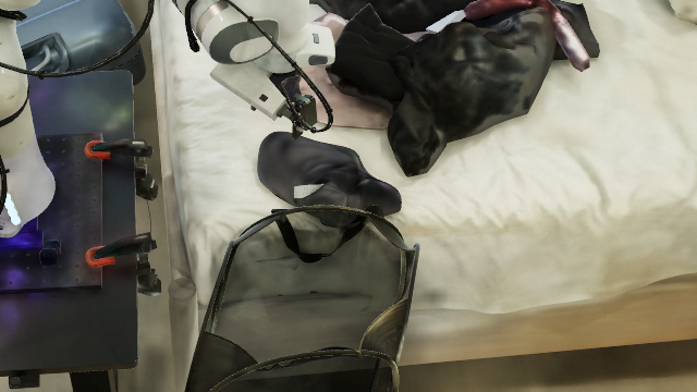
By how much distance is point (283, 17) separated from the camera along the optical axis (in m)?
2.358

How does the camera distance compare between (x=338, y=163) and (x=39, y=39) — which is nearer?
(x=338, y=163)

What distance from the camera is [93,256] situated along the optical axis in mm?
2415

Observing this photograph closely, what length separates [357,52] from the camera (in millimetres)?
2715

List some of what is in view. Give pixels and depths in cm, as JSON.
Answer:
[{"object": "red curved tube", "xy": [569, 41], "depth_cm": 279.4}]

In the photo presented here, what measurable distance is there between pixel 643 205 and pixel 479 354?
18.46 inches

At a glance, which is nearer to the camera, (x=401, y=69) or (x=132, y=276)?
(x=132, y=276)

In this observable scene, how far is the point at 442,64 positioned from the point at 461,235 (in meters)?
0.294

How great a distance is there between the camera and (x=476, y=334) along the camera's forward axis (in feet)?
9.506

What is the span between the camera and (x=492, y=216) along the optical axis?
104.54 inches

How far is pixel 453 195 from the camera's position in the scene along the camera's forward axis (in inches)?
105.01

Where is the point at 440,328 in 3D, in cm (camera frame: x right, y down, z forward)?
(16.9, 24.3, 286.3)

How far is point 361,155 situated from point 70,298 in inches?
23.45

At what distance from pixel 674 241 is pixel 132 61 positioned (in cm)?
121.7

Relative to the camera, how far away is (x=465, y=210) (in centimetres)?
265.3

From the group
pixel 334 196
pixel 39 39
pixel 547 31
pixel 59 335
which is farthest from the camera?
pixel 39 39

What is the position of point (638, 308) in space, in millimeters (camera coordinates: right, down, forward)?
(540, 210, 2903)

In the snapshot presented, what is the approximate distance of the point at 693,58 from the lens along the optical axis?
289.4cm
